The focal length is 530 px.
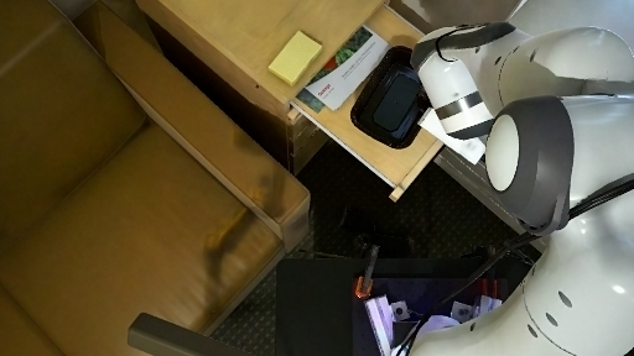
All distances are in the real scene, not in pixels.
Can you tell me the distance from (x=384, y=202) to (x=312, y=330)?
2.927 feet

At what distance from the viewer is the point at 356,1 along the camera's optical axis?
1.246 metres

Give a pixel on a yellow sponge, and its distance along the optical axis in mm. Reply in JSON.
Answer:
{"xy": [303, 55], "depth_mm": 1183}

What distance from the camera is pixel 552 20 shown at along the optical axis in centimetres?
120.4

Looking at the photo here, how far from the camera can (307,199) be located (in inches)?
47.35

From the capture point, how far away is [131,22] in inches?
58.16

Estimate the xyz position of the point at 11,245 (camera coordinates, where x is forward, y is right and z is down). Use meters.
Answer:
(1.398, -0.805, 0.178)

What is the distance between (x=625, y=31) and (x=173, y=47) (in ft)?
3.760

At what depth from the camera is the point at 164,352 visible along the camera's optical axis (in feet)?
1.885

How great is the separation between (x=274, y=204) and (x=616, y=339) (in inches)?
31.17

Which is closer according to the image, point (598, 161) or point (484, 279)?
point (598, 161)

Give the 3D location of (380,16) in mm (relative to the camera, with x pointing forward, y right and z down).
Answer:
(1279, 154, -390)

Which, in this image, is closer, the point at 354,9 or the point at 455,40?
the point at 455,40

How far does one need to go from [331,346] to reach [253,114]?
27.13 inches

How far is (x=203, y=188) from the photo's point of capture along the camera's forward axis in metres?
1.424

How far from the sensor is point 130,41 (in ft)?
4.096

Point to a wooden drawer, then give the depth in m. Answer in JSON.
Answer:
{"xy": [294, 146], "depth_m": 1.458}

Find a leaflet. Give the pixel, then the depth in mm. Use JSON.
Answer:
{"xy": [315, 104], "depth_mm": 1220}

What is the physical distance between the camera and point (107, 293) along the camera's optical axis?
4.388ft

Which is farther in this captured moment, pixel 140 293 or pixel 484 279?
pixel 140 293
